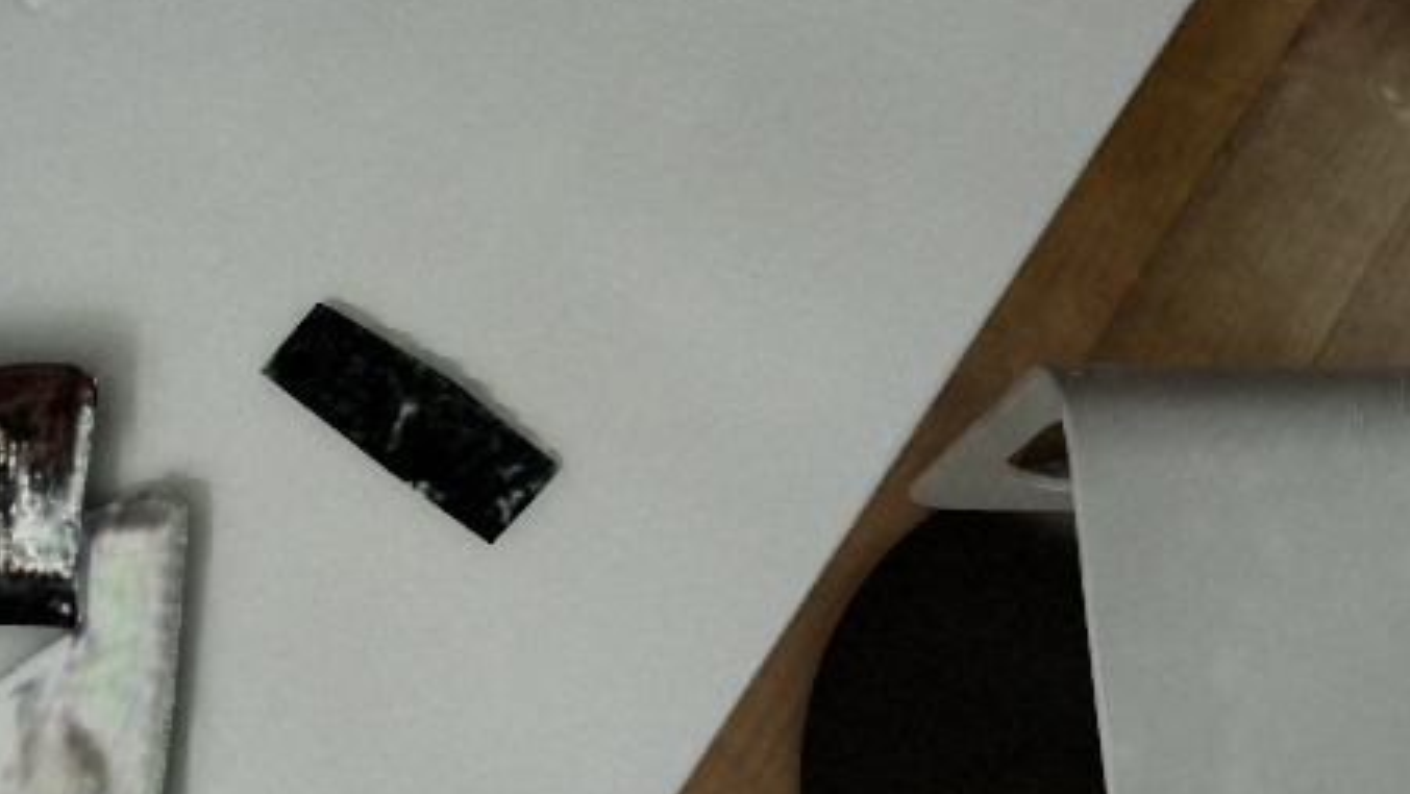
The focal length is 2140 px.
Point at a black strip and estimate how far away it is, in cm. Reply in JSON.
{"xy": [392, 417], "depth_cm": 77.9}
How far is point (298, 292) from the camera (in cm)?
80.3
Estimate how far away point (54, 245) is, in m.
0.812
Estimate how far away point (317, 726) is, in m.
0.737
